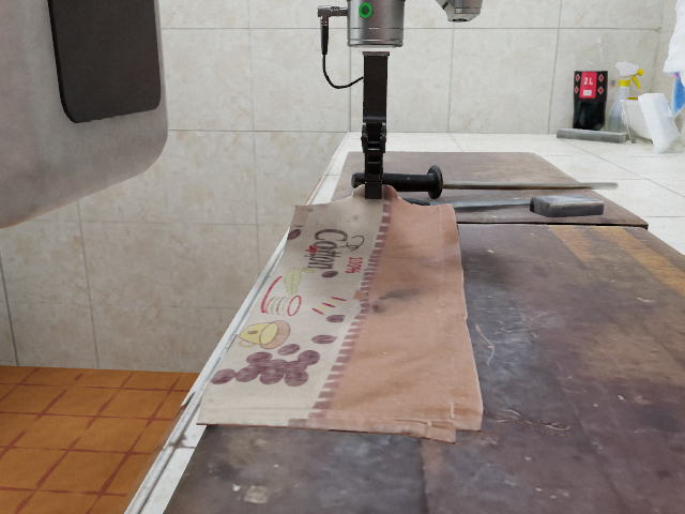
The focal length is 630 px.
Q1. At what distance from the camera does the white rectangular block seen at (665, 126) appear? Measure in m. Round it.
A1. 1.6 metres.

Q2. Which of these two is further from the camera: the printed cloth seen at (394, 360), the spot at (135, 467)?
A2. The spot at (135, 467).

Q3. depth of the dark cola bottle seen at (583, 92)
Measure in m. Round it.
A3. 1.9 metres.

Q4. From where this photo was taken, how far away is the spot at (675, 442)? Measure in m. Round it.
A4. 0.3 metres.

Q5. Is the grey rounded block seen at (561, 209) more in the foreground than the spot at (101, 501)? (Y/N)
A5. Y.

